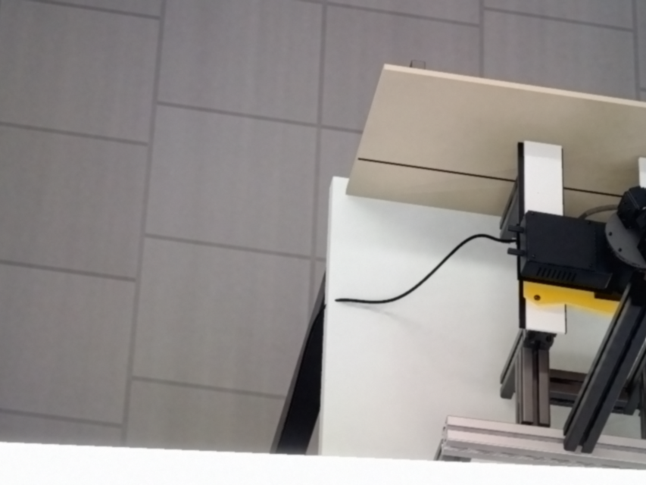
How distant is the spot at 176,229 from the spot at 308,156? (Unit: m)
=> Estimated: 0.31 m.
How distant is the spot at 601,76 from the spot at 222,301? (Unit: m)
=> Estimated: 0.95 m.
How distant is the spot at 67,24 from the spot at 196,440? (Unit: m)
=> Estimated: 0.92 m.
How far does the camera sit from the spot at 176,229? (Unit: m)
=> It's about 5.06 m away.
